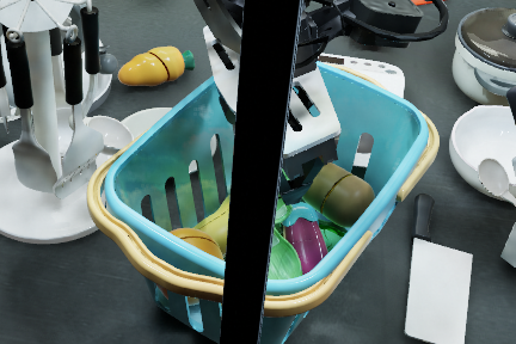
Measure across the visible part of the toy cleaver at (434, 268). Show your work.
Real size ≈ 5.3 cm
Opposite edges: (411, 267), (470, 271)
Size in pixels = sqrt((470 - 411)^2 + (271 - 267)^2) = 59 px
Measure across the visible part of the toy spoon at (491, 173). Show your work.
Real size ≈ 3.7 cm
Opposite edges: (484, 158), (504, 199)
Size in pixels = sqrt((504 - 484)^2 + (199 - 158)^2) = 46 px
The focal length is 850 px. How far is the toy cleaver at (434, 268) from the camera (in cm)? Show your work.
Distance from the camera = focal length * real size / size in pixels = 850 * 5.3 / 59 = 76.4 cm
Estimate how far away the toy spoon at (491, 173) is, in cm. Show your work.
Distance from the camera = focal length * real size / size in pixels = 850 * 3.7 / 46 = 68.4 cm
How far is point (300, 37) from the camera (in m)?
0.551
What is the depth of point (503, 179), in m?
0.710
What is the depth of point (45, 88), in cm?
68.9
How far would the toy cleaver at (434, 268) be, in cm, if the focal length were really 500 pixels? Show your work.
Distance from the camera = focal length * real size / size in pixels = 500 * 5.3 / 59 = 44.9 cm
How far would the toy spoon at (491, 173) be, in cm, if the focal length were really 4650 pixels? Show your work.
Distance from the camera = focal length * real size / size in pixels = 4650 * 3.7 / 46 = 374.0 cm
